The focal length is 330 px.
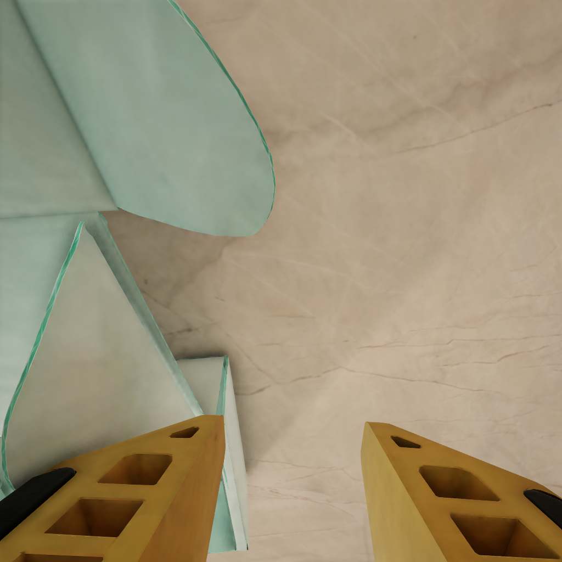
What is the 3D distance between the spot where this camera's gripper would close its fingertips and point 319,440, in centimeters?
13.4

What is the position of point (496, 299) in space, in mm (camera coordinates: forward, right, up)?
(169, 110, -9)

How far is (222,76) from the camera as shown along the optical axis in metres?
0.033

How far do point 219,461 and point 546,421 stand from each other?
23.1cm

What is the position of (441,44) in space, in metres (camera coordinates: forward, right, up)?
(0.119, 0.058, 0.085)

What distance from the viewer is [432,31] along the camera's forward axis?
11.7 centimetres

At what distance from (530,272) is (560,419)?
119mm

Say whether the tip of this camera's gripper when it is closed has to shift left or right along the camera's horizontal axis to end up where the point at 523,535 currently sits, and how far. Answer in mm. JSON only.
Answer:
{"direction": "right", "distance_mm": 33}

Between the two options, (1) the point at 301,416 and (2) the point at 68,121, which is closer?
(2) the point at 68,121

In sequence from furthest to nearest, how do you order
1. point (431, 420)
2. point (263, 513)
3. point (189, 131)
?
1. point (263, 513)
2. point (431, 420)
3. point (189, 131)

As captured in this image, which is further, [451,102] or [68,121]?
[451,102]

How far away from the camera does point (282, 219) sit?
144 millimetres

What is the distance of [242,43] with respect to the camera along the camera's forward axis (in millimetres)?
115

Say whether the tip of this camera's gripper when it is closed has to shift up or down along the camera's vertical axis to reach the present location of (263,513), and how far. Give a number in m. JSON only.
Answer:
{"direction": "down", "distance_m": 0.125}

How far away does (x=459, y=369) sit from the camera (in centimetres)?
18.9

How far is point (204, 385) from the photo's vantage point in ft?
0.500

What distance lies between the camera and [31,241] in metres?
0.063

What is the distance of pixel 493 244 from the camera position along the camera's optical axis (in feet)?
0.511

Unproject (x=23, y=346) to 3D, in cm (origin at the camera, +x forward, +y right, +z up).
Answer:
(8.7, -6.7, -1.7)

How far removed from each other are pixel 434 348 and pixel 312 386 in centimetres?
7.0

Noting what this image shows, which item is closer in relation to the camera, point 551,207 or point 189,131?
point 189,131

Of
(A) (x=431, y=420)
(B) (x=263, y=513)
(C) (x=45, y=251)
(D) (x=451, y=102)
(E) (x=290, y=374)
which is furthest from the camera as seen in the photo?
(B) (x=263, y=513)

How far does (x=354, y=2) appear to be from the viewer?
0.369 feet

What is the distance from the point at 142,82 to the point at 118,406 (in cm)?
7.0

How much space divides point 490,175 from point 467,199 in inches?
0.50

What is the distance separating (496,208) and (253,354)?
0.134 meters

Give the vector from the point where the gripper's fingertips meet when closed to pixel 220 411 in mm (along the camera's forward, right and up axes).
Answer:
(63, -30, -19)
